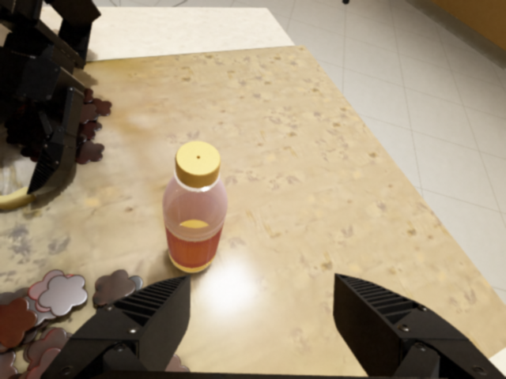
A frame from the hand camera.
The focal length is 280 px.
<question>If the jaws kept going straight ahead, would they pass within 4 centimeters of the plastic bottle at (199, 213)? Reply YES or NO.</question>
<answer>NO</answer>
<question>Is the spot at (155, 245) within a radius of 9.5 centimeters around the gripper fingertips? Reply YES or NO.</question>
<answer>NO</answer>
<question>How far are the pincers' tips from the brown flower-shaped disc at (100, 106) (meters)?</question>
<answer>Close to 0.40 meters.</answer>
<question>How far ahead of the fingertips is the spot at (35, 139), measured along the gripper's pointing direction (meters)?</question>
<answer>It's 0.20 meters.</answer>
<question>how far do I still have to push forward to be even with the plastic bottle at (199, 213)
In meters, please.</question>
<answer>Roughly 0.05 meters.</answer>
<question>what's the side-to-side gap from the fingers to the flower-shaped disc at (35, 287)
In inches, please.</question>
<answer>It comes to 9 inches to the left.</answer>
